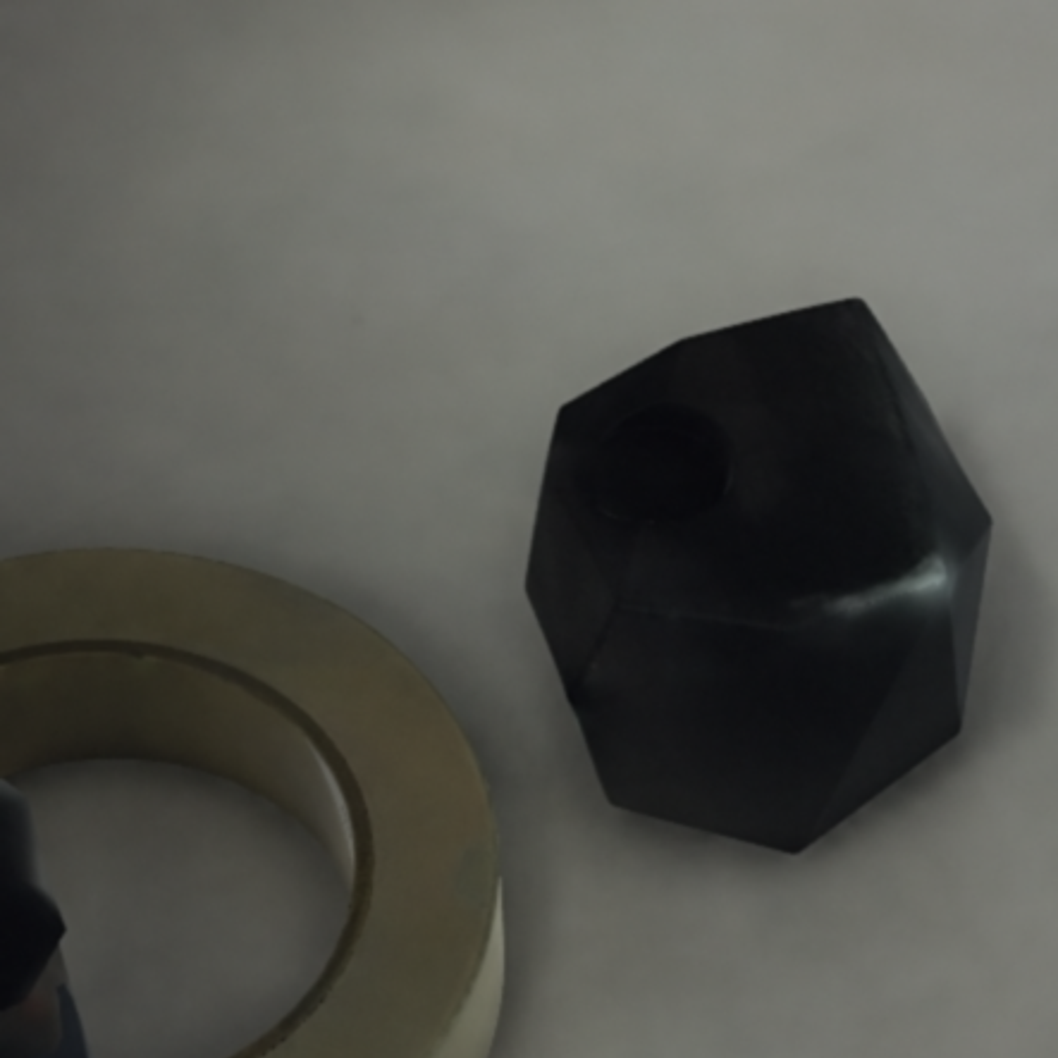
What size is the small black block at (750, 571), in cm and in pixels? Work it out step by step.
True size ≈ 7.2 cm
Endpoints: (635, 363), (876, 797)
Apparent size = √((876 - 635)² + (797 - 363)²) = 496 px
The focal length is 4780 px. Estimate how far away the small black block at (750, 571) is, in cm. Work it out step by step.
Distance from the camera = focal length × true size / apparent size = 4780 × 7.2 / 496 = 69.4 cm
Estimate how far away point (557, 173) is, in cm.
78.2
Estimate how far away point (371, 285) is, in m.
0.765
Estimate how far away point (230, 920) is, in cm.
68.6
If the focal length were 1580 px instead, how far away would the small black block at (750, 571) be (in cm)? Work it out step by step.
Distance from the camera = focal length × true size / apparent size = 1580 × 7.2 / 496 = 22.9 cm
